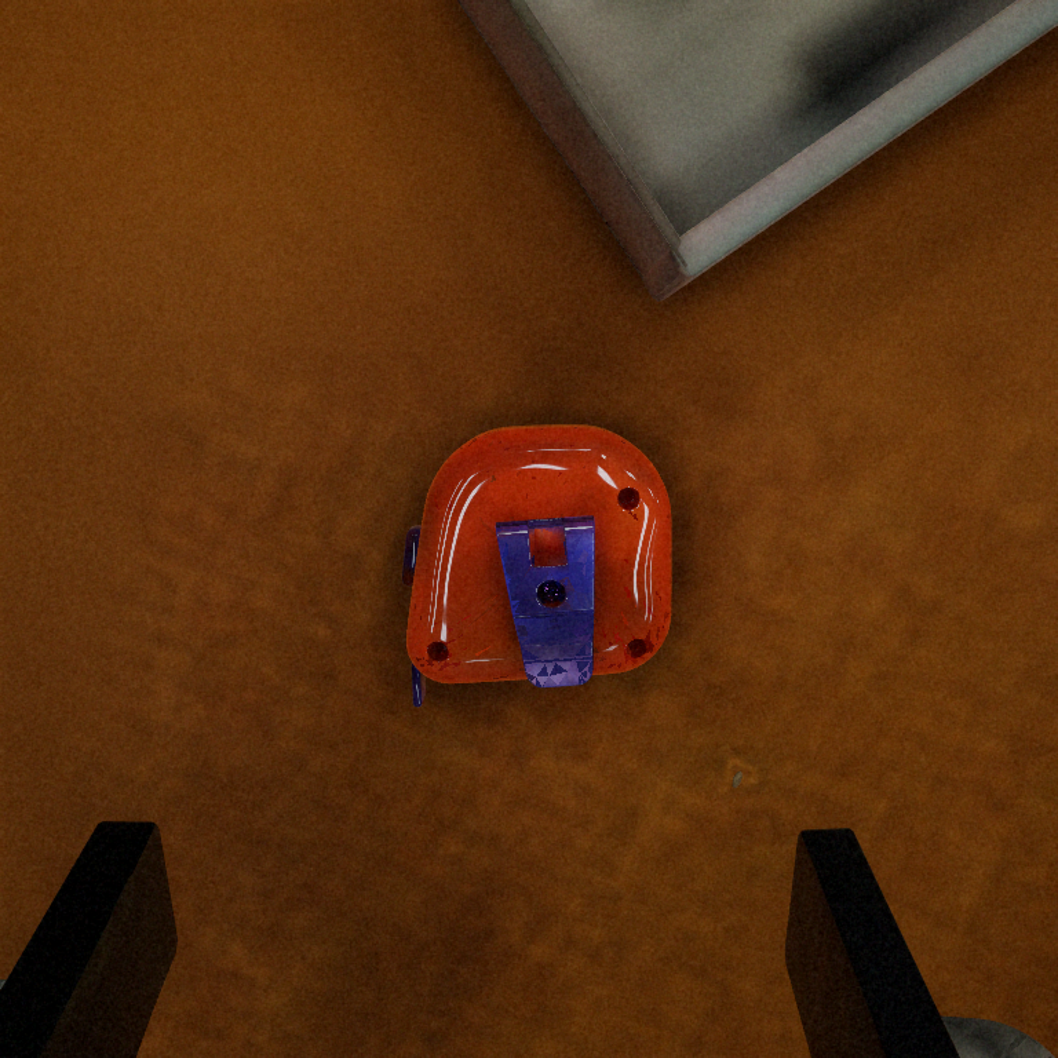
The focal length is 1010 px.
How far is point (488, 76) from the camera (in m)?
0.22
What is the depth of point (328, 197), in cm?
22.7
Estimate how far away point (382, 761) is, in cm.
24.6
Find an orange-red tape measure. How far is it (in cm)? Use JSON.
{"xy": [518, 566], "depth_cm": 19.8}
